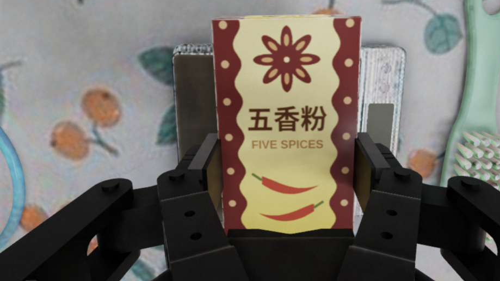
Along the gripper's pointing direction, would the green brush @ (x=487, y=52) lie beyond a 3 inches advance? Yes or no?
no

Along the gripper's pointing direction, would the light blue ring lie beyond a 1 inch advance? Yes or no?
yes

In the eye-in-hand camera, how far vertically is the green brush from the gripper's approach line? Use a full sentence.
For the arm to point straight at the green brush, its up/down shift in the gripper's own frame is 1.5 inches up.

